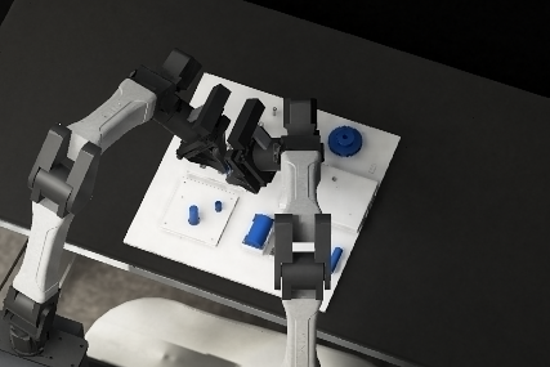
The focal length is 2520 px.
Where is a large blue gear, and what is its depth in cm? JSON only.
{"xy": [338, 138], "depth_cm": 454.3}
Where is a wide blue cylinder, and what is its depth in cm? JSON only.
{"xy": [258, 225], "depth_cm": 445.1}
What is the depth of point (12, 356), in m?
4.398
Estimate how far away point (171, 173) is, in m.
4.548
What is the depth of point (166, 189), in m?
4.532
